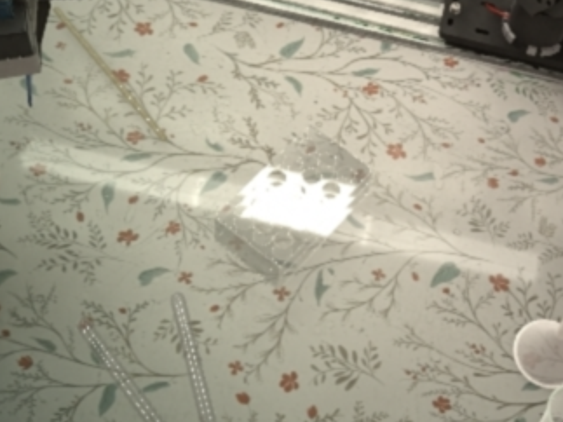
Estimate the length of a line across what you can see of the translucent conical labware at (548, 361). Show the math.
True span ≈ 5.8 cm
Opposite edges: (545, 319), (550, 388)
Span in pixels = √((550 − 545)² + (388 − 319)²) = 69 px
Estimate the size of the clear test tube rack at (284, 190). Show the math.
True span ≈ 13.6 cm
Opposite edges: (240, 259), (345, 147)
Span in pixels = √((345 − 240)² + (259 − 147)²) = 154 px
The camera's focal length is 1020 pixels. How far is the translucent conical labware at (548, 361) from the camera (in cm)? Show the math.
Distance from the camera = focal length × true span / span in pixels = 1020 × 5.8 / 69 = 85.7 cm
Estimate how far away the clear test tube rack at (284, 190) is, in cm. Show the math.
Distance from the camera = focal length × true span / span in pixels = 1020 × 13.6 / 154 = 90.1 cm
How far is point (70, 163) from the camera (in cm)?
92.7
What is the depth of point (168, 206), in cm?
91.6
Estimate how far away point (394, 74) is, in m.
1.046
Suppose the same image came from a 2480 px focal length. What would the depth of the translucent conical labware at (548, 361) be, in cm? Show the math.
Distance from the camera = focal length × true span / span in pixels = 2480 × 5.8 / 69 = 208.5 cm
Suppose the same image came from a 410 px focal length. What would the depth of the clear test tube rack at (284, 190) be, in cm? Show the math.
Distance from the camera = focal length × true span / span in pixels = 410 × 13.6 / 154 = 36.2 cm
